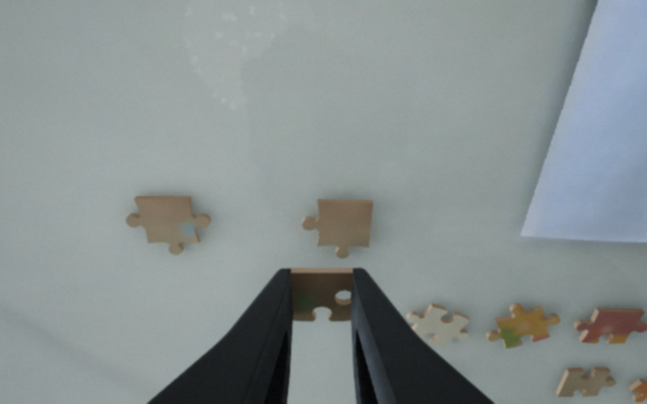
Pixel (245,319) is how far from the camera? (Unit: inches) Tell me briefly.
Somewhere near 2.5 inches.
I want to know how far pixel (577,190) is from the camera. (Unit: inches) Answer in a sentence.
I'd estimate 4.3 inches.
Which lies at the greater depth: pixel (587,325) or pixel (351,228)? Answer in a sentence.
The farther one is pixel (587,325).
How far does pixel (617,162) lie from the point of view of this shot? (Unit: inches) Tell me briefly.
Somewhere near 4.0 inches.
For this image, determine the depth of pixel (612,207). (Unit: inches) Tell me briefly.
Around 4.3 inches.
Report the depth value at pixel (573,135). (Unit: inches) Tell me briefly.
Looks like 3.9 inches.
